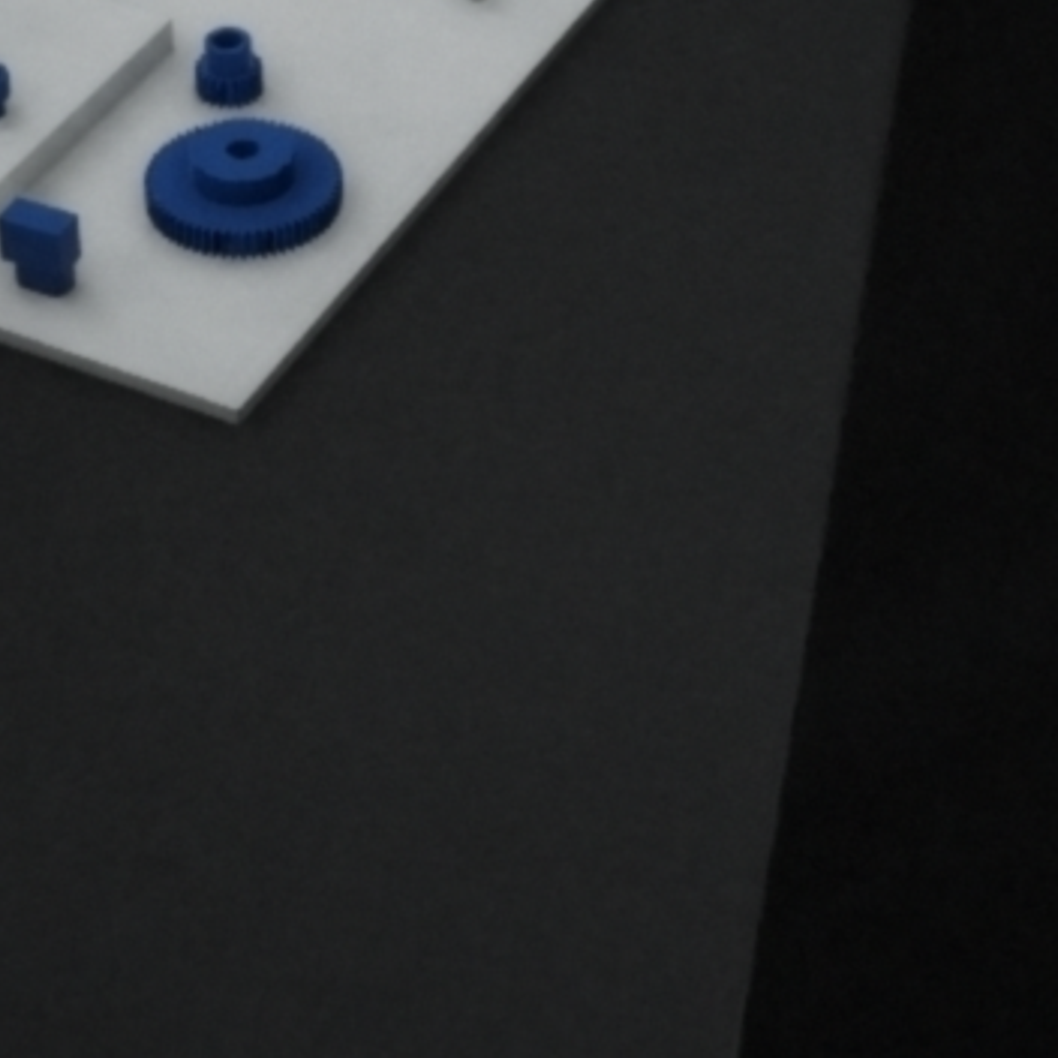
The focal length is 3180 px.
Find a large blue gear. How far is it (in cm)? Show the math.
Pixel: (250, 211)
Edge pixels: (145, 189), (342, 189)
Size in the image = 342 - 145 = 197 px
Actual size ~ 6.2 cm
Depth = focal length * actual size / size in the image = 3180 * 6.2 / 197 = 100.1 cm
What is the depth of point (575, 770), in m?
0.836
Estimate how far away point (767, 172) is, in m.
1.051
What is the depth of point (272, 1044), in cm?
76.2
